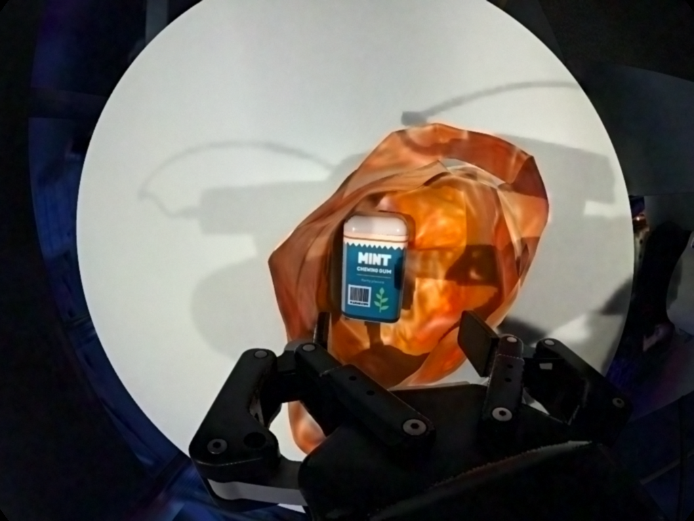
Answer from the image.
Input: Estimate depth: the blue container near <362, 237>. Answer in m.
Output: About 0.242 m.
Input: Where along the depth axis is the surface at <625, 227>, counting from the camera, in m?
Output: About 0.221 m.
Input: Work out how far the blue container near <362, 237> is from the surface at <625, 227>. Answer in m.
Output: Around 0.298 m, point to point.
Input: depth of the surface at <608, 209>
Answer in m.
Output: The depth is 0.223 m.
